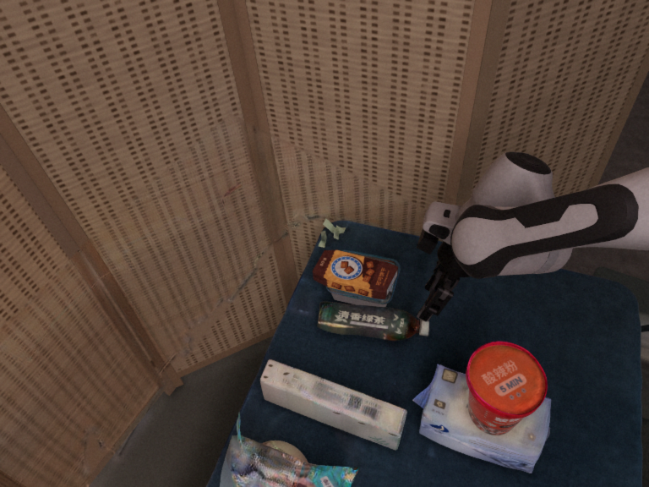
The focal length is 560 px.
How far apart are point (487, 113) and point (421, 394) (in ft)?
1.930

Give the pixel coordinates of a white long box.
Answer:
(331, 407)

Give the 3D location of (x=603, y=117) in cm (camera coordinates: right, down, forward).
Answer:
(68.2, -30.7, 136.6)

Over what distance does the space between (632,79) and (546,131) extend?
0.236 meters

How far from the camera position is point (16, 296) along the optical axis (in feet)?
4.047

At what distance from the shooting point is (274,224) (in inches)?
63.89

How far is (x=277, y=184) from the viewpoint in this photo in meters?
1.507

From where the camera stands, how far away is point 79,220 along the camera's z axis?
1.299 metres

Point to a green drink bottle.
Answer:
(357,317)

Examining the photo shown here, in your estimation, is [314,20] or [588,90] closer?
[314,20]

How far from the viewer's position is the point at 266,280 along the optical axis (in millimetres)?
1775

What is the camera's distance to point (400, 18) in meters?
1.045

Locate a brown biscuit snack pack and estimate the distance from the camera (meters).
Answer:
(376,284), 1.122 meters

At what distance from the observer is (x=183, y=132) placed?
1283mm

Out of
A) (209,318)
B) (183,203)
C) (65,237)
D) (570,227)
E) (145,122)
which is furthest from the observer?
(209,318)

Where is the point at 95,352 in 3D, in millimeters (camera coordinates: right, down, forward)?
(-623, 295, 1518)

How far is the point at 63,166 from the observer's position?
119.0cm

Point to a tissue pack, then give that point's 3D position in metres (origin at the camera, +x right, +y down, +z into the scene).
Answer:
[441,406], at (0.199, 0.277, 0.951)

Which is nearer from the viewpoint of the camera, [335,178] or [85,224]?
[85,224]

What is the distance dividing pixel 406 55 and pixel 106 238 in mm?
827

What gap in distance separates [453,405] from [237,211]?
815 millimetres
